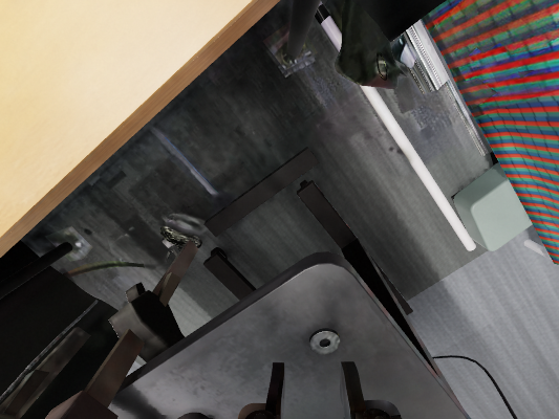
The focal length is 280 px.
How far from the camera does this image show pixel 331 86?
914 mm

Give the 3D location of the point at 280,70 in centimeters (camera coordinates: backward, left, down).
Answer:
(-90.2, -0.5, -44.1)

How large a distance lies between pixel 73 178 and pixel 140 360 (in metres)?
1.43

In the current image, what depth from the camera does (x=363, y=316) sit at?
185 millimetres

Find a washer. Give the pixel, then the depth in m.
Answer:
[330, 346], 0.188 m

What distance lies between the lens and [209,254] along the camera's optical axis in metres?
1.12

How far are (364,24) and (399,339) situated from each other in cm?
87.0

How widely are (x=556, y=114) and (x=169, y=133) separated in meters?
1.03

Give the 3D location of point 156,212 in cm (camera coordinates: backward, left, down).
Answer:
(-106.3, 44.5, 1.0)

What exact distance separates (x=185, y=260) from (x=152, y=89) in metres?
0.27

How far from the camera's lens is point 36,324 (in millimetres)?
969

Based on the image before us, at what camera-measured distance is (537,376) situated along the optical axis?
133.0cm

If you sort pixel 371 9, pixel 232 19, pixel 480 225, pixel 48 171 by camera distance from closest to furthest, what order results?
1. pixel 232 19
2. pixel 48 171
3. pixel 371 9
4. pixel 480 225

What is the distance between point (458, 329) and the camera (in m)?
1.24

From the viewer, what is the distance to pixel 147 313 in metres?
0.25

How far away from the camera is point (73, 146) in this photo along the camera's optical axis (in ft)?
0.45

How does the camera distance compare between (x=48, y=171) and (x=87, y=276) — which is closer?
(x=48, y=171)

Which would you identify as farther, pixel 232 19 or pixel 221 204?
pixel 221 204
